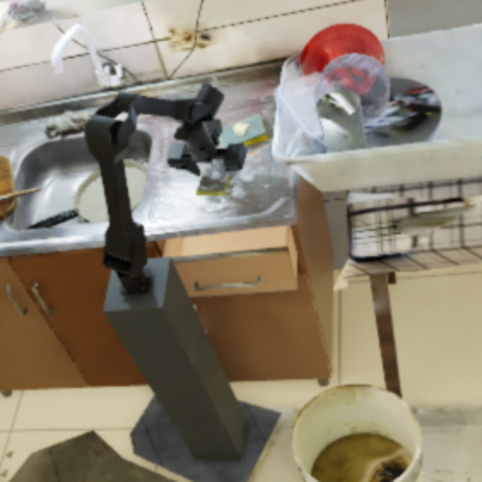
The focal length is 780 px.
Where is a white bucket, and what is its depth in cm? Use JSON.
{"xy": [337, 446], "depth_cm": 202.6}
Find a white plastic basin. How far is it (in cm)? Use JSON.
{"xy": [476, 132], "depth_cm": 182.4}
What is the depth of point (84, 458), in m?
2.43
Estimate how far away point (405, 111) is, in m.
1.76
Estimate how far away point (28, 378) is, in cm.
249.6
